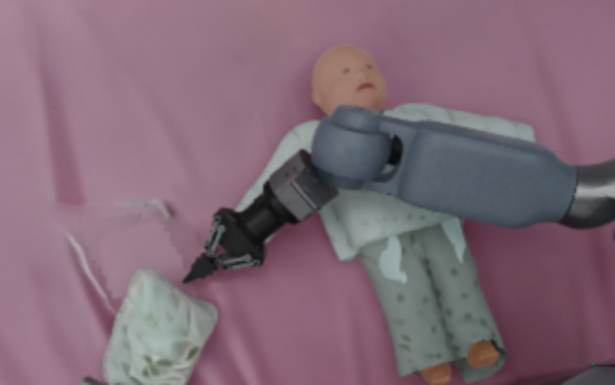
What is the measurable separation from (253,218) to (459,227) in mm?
310

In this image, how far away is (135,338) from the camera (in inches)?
36.38

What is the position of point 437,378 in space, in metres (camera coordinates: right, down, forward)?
(0.164, 0.247, 0.974)

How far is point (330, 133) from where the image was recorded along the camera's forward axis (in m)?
0.865

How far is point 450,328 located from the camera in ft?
3.317

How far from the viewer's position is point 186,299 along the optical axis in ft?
3.131

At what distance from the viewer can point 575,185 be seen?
86.9cm

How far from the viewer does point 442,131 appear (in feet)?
2.828

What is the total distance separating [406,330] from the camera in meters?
0.991

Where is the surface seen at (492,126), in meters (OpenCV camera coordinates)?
(0.266, -0.096, 1.146)

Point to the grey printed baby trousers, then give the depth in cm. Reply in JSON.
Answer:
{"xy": [422, 308], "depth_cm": 99.8}

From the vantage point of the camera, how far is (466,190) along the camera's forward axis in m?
0.870
